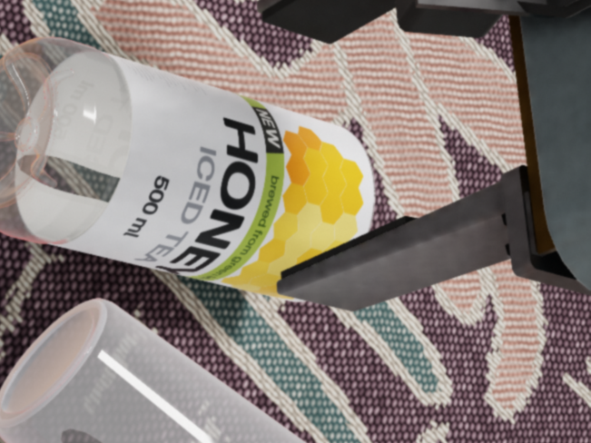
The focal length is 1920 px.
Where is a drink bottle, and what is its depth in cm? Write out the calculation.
Pixel: (227, 176)
Opposite edges: (139, 265), (198, 81)
Size in pixels = sqrt((198 - 139)**2 + (265 - 81)**2) = 193 px
True size ~ 5.6 cm
Distance from the camera = focal length * true size / size in pixels = 1920 * 5.6 / 193 = 55.7 cm
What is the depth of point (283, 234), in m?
0.566
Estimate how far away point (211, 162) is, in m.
0.546
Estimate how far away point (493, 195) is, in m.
0.481
